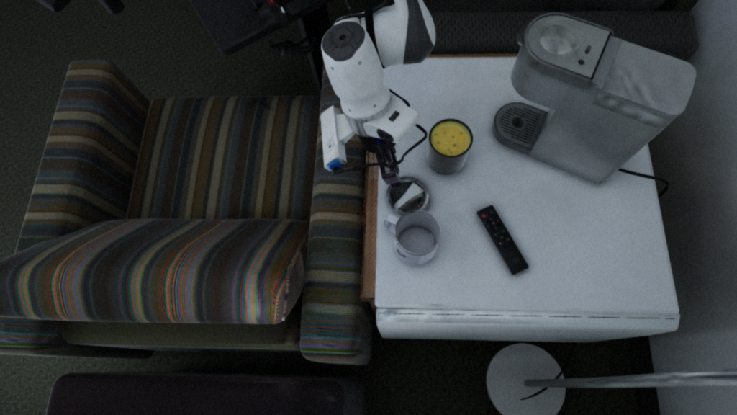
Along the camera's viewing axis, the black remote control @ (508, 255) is 96 cm out.
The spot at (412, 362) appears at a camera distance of 156 cm.
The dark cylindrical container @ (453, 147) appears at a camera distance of 96 cm.
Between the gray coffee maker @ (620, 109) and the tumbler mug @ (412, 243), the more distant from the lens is the tumbler mug.
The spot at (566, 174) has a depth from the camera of 103 cm.
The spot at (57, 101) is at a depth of 198 cm.
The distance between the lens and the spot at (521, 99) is 109 cm.
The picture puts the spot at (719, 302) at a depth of 113 cm.
